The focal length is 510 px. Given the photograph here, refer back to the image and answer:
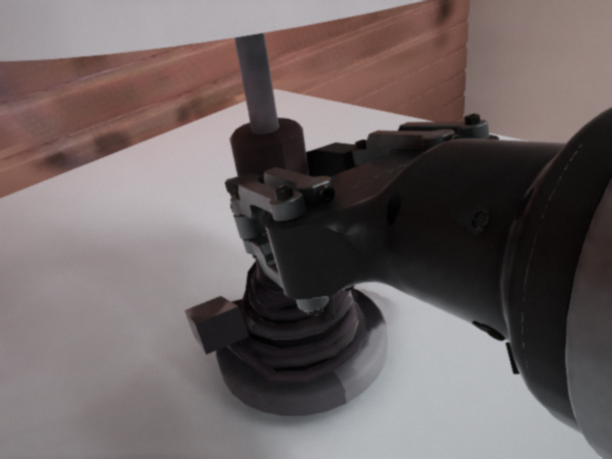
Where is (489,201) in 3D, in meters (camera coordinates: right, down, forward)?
(0.040, -0.006, 0.110)

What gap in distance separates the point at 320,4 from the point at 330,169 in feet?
0.426

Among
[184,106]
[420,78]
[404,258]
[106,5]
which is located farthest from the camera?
[420,78]

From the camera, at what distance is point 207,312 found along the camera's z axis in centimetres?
28.2

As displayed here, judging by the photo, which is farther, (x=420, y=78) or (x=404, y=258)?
(x=420, y=78)

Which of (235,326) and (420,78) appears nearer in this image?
(235,326)

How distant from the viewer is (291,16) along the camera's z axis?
109mm

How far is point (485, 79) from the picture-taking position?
4.151 ft

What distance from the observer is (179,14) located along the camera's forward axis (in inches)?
4.23

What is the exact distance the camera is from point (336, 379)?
26.8 centimetres

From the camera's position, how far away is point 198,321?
0.865 feet

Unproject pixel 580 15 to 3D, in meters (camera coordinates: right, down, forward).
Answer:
(0.569, -0.442, 1.055)

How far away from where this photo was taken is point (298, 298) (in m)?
0.153

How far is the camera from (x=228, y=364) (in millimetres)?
287

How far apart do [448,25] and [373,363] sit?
109.3 cm

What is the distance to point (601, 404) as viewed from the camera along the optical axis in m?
0.077

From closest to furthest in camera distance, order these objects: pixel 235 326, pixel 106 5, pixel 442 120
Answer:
pixel 106 5 < pixel 235 326 < pixel 442 120

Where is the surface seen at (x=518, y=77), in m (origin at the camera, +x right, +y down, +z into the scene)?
(0.503, -0.358, 1.205)

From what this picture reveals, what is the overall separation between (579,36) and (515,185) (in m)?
1.174

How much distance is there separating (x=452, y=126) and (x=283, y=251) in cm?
8.3

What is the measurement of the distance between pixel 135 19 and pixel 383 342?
0.226 meters

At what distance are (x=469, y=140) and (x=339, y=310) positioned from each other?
0.498 feet

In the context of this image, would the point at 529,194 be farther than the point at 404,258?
No
